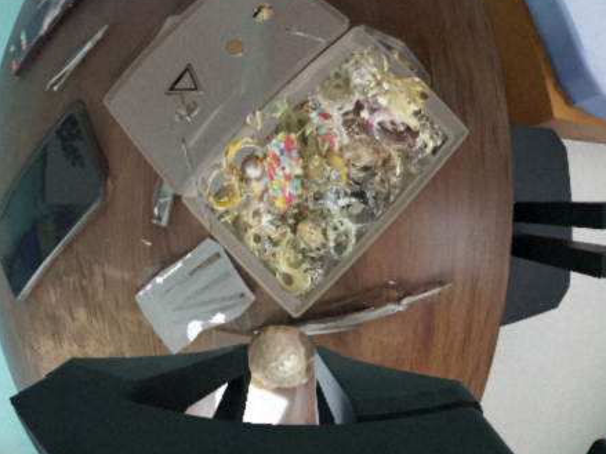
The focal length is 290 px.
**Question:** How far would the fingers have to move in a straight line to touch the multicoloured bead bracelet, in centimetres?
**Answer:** The fingertips are 7.0 cm from the multicoloured bead bracelet.

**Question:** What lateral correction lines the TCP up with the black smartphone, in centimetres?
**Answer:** Just about 19.5 cm left.

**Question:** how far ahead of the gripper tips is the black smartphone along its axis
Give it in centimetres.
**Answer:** 5.2 cm along the approach axis.

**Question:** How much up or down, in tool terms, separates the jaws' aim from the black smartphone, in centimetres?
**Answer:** Move 5.6 cm up.

